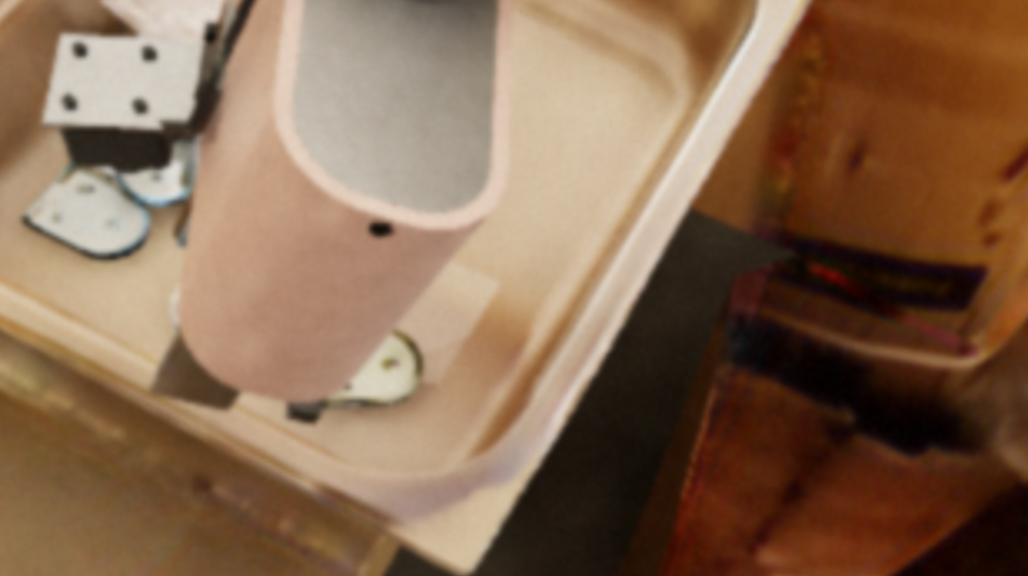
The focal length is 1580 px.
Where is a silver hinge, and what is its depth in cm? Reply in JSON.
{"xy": [104, 204], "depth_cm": 62.2}
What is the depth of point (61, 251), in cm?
61.6
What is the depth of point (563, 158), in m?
0.687
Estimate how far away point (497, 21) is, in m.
0.339
